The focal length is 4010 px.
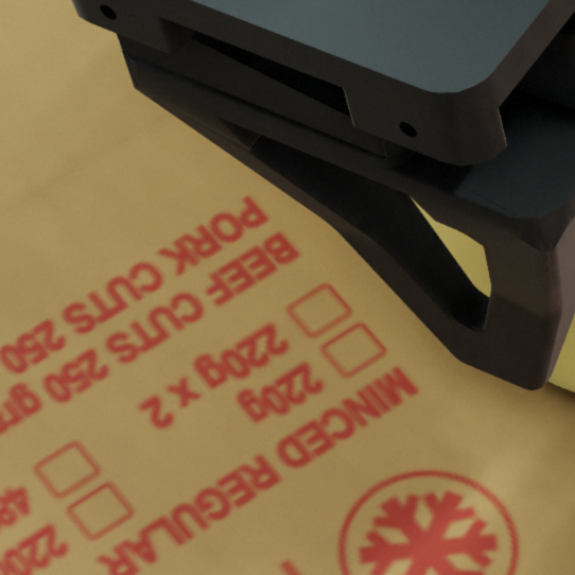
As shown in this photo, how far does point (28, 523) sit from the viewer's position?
57.5cm

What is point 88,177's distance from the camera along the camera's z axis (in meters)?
0.61

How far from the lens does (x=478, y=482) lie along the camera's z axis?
57.7cm

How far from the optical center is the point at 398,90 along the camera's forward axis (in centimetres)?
46.5

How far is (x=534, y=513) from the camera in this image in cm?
57.4

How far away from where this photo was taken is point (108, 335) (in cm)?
59.2

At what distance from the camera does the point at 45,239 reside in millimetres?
601

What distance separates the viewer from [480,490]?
57.6 centimetres

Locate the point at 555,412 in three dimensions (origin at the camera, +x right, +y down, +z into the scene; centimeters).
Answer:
(3.9, 1.8, 58.3)

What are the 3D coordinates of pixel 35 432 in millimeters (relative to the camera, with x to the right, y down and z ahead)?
(-37, 21, 583)

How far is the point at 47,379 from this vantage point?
0.59 metres
